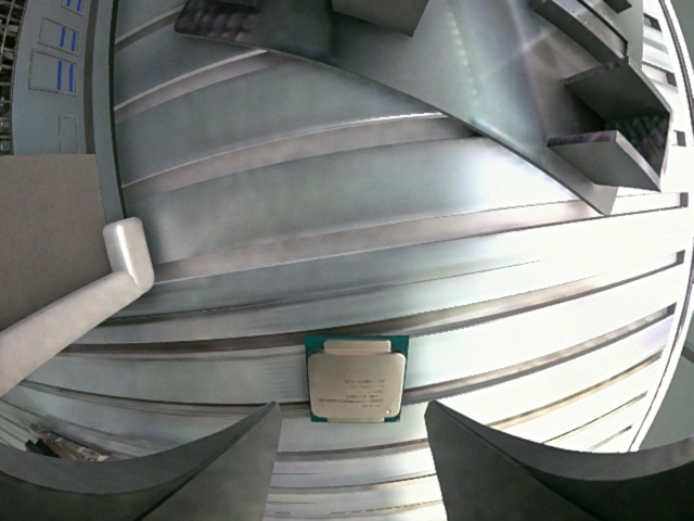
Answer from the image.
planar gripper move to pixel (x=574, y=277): right by 11 centimeters / up by 4 centimeters
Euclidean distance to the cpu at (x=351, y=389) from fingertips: 2 centimeters
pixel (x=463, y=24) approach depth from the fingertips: 6 centimeters
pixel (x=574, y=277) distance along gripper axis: 4 centimeters
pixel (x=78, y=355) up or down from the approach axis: down
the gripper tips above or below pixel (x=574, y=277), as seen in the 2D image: below
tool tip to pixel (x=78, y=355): 19 centimeters
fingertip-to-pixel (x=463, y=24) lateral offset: right by 4 centimeters
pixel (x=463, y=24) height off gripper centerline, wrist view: up by 14 centimeters
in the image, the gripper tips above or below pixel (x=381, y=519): above
